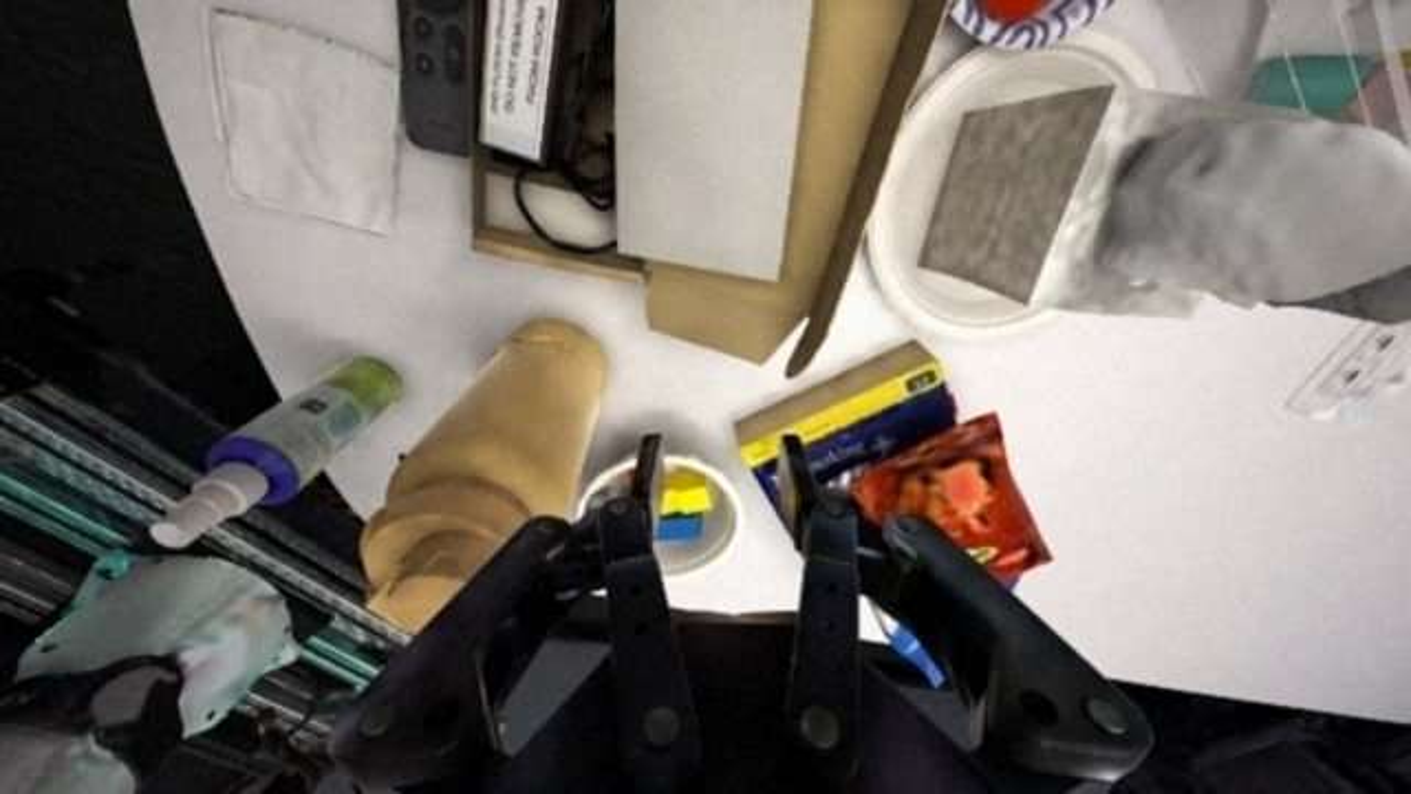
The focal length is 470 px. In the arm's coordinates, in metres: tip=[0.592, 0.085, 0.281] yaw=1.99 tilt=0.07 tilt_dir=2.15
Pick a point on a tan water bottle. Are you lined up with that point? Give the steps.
Tan water bottle: pixel (525, 457)
Going straight down, the gripper lands at: (695, 306)
Gap right in the picture ≈ -0.093 m
Gap up in the picture ≈ -0.039 m
Picture right, in the arm's axes = (cos(yaw), sin(yaw)) = (cos(1.99), sin(1.99)) = (-0.407, 0.913)
Picture up, in the arm's axes = (-sin(yaw), cos(yaw)) = (-0.913, -0.407)
Move = gap right × picture right + gap up × picture up = -0.093 × (-0.407, 0.913) + (-0.039) × (-0.913, -0.407) = (0.073, -0.069) m
New position = tip + move = (0.592, 0.085) + (0.073, -0.069) = (0.665, 0.016) m
Length of the move = √(0.073² + (-0.069)²) = 0.100 m
Lined up (within 0.02 m)? 0.100 ≥ 0.02, so no
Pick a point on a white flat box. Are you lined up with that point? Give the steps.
White flat box: pixel (722, 111)
Going straight down, the gripper lands at: (695, 306)
Gap right in the picture ≈ 0.017 m
Gap up in the picture ≈ 0.120 m
Picture right, in the arm's axes = (cos(yaw), sin(yaw)) = (cos(1.99), sin(1.99)) = (-0.407, 0.913)
Picture up, in the arm's axes = (-sin(yaw), cos(yaw)) = (-0.913, -0.407)
Move = gap right × picture right + gap up × picture up = 0.017 × (-0.407, 0.913) + 0.120 × (-0.913, -0.407) = (-0.116, -0.033) m
New position = tip + move = (0.592, 0.085) + (-0.116, -0.033) = (0.476, 0.052) m
Length of the move = √((-0.116)² + (-0.033)²) = 0.121 m
Lined up (within 0.02 m)? 0.121 ≥ 0.02, so no
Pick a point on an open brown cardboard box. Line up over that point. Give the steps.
Open brown cardboard box: pixel (865, 62)
Going straight down, the gripper lands at: (695, 306)
Gap right in the picture ≈ 0.097 m
Gap up in the picture ≈ 0.143 m
Picture right, in the arm's axes = (cos(yaw), sin(yaw)) = (cos(1.99), sin(1.99)) = (-0.407, 0.913)
Picture up, in the arm's axes = (-sin(yaw), cos(yaw)) = (-0.913, -0.407)
Move = gap right × picture right + gap up × picture up = 0.097 × (-0.407, 0.913) + 0.143 × (-0.913, -0.407) = (-0.170, 0.030) m
New position = tip + move = (0.592, 0.085) + (-0.170, 0.030) = (0.422, 0.115) m
Length of the move = √((-0.170)² + 0.030²) = 0.173 m
Lined up before moving (within 0.02 m)? 0.173 ≥ 0.02, so no
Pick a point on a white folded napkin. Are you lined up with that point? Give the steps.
White folded napkin: pixel (298, 117)
Going straight down, the gripper lands at: (695, 306)
Gap right in the picture ≈ -0.267 m
Gap up in the picture ≈ 0.121 m
Picture right, in the arm's axes = (cos(yaw), sin(yaw)) = (cos(1.99), sin(1.99)) = (-0.407, 0.913)
Picture up, in the arm's axes = (-sin(yaw), cos(yaw)) = (-0.913, -0.407)
Move = gap right × picture right + gap up × picture up = -0.267 × (-0.407, 0.913) + 0.121 × (-0.913, -0.407) = (-0.002, -0.293) m
New position = tip + move = (0.592, 0.085) + (-0.002, -0.293) = (0.590, -0.208) m
Length of the move = √((-0.002)² + (-0.293)²) = 0.293 m
Lined up (within 0.02 m)? 0.293 ≥ 0.02, so no
